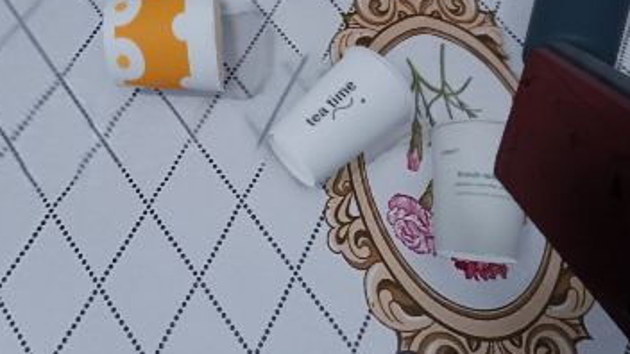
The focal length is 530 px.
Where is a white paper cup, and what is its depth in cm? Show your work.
Location: (360, 113)
Opposite edges: (291, 171), (395, 67)
Apparent span = √((395 - 291)² + (171 - 67)²) = 147 px
Physical span ≈ 10.7 cm
Depth = focal length × physical span / apparent span = 530 × 10.7 / 147 = 38.6 cm
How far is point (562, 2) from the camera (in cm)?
41.5
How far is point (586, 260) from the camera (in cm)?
6.3
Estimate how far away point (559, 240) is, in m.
0.068
